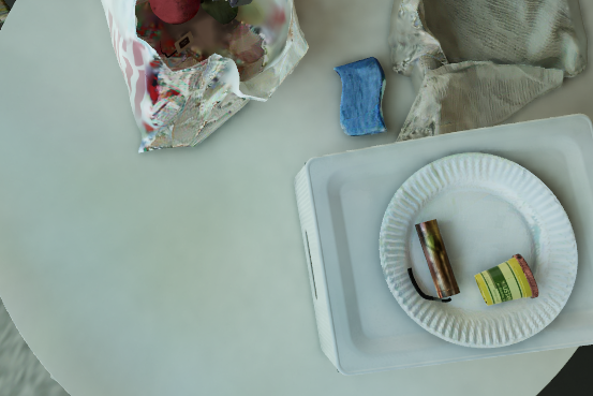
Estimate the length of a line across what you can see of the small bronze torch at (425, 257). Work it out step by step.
Physical size ≈ 9.2 cm
Edge pixels: (415, 224), (440, 301)
Size in the image = sqrt((440 - 415)^2 + (301 - 224)^2) = 81 px
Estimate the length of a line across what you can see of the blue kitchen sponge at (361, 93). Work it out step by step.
Physical size ≈ 11.6 cm
Edge pixels: (358, 60), (367, 135)
Size in the image = sqrt((367 - 358)^2 + (135 - 60)^2) = 76 px
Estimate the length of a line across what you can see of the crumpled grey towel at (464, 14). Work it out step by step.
Physical size ≈ 28.3 cm
Edge pixels: (390, 20), (579, 6)
Size in the image = sqrt((579 - 390)^2 + (20 - 6)^2) = 190 px
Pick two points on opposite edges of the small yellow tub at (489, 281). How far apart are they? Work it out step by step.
Physical size ≈ 4.1 cm
Edge pixels: (497, 265), (514, 299)
Size in the image = sqrt((514 - 497)^2 + (299 - 265)^2) = 38 px
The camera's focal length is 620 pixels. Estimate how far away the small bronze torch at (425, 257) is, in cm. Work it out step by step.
Distance = focal length * physical size / size in the image = 620 * 9.2 / 81 = 70.4 cm
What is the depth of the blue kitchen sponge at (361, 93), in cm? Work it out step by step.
Distance = focal length * physical size / size in the image = 620 * 11.6 / 76 = 94.6 cm
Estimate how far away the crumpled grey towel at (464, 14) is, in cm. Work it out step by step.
Distance = focal length * physical size / size in the image = 620 * 28.3 / 190 = 92.3 cm
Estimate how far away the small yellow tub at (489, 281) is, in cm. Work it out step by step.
Distance = focal length * physical size / size in the image = 620 * 4.1 / 38 = 66.9 cm
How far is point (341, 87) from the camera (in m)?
0.943
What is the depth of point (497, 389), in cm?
86.1
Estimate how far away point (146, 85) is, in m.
0.880
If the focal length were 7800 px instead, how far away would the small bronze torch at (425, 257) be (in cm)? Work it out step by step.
Distance = focal length * physical size / size in the image = 7800 * 9.2 / 81 = 885.9 cm
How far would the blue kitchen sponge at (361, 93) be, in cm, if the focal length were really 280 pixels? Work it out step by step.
Distance = focal length * physical size / size in the image = 280 * 11.6 / 76 = 42.7 cm
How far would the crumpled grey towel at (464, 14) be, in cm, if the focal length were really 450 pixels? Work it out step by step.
Distance = focal length * physical size / size in the image = 450 * 28.3 / 190 = 67.0 cm
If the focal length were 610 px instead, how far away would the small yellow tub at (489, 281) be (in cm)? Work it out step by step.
Distance = focal length * physical size / size in the image = 610 * 4.1 / 38 = 65.8 cm
